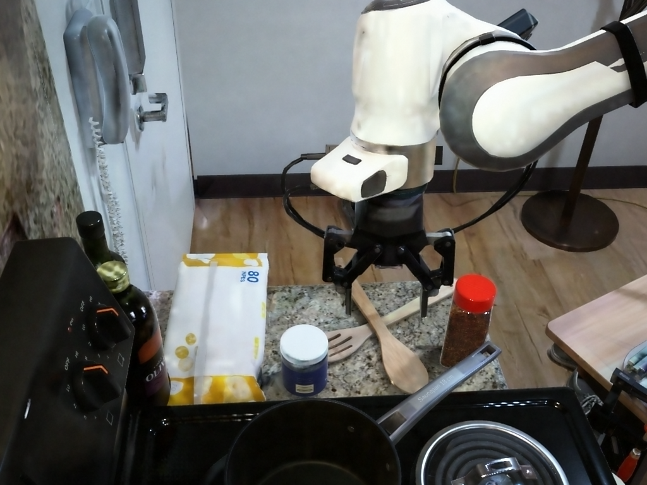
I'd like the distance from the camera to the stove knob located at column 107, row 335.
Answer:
around 0.690m
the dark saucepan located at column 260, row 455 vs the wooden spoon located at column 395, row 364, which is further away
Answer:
the wooden spoon
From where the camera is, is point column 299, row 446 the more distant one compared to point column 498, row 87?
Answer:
yes
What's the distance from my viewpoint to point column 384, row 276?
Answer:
around 2.454m
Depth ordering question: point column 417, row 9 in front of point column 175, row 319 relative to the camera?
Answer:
yes
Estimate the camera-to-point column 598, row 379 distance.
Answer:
around 1.160m
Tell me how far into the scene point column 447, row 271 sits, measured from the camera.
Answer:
around 0.761m
